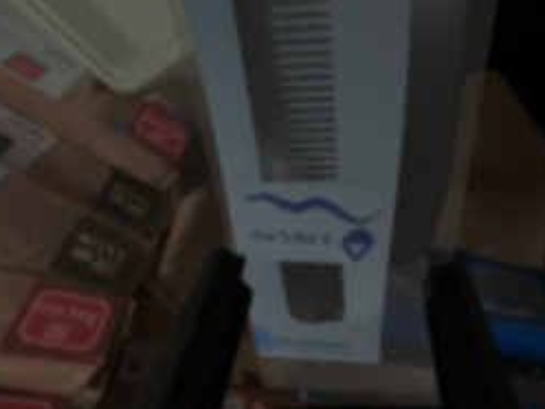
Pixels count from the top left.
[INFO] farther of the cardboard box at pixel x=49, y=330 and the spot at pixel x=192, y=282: The spot at pixel x=192, y=282
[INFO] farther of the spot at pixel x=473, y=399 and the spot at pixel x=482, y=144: The spot at pixel x=482, y=144
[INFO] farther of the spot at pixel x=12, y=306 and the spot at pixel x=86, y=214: The spot at pixel x=86, y=214
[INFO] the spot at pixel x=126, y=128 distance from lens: 0.36 meters
